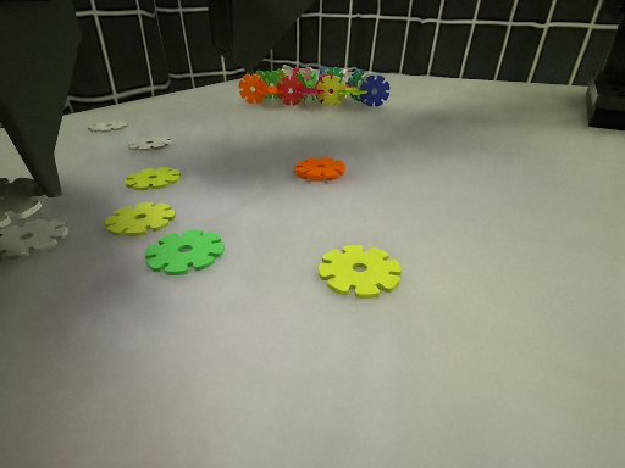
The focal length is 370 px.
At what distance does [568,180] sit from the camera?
221 millimetres

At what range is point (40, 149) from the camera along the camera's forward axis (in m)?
0.11

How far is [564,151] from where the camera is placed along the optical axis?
0.879ft

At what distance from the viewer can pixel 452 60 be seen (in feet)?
1.96

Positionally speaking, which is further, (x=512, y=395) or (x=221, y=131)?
(x=221, y=131)

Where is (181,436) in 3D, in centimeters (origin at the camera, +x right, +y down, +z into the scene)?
(-3.1, 4.9, 8.8)

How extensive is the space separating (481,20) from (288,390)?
65.2 cm

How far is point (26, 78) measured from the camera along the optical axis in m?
0.09

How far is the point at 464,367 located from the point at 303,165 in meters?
0.16

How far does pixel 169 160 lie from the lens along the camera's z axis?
25.7cm

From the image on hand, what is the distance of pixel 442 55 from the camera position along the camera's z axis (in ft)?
1.97

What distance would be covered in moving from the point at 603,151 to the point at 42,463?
0.35m

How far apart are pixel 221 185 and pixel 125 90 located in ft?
0.99

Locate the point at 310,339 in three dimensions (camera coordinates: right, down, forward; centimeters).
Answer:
(-0.1, 3.3, 11.4)

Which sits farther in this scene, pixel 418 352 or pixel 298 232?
pixel 298 232

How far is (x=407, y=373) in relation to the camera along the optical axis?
10.3cm

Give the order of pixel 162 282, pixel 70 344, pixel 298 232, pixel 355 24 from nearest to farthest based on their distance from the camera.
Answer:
pixel 70 344 < pixel 162 282 < pixel 298 232 < pixel 355 24
